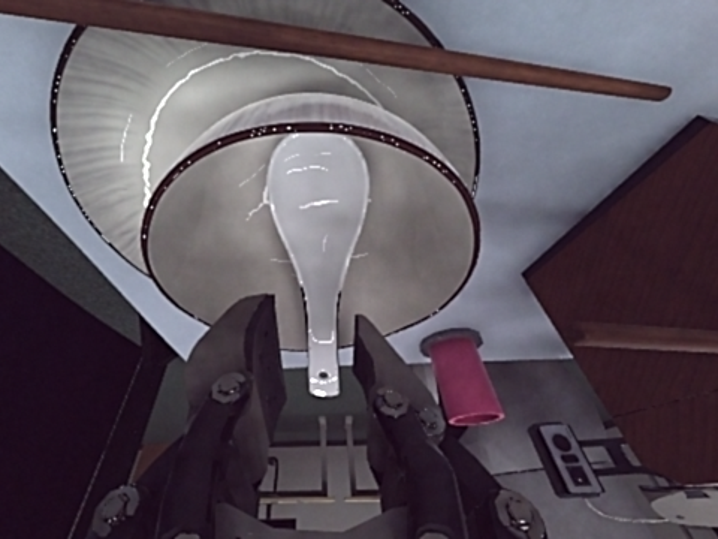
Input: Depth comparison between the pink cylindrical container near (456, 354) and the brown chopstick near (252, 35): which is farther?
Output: The pink cylindrical container.
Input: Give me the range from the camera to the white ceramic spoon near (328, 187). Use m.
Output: 0.126 m.
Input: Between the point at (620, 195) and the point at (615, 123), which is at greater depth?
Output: The point at (620, 195).
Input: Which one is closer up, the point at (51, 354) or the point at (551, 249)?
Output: The point at (551, 249).
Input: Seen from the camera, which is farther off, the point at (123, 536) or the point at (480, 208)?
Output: The point at (480, 208).
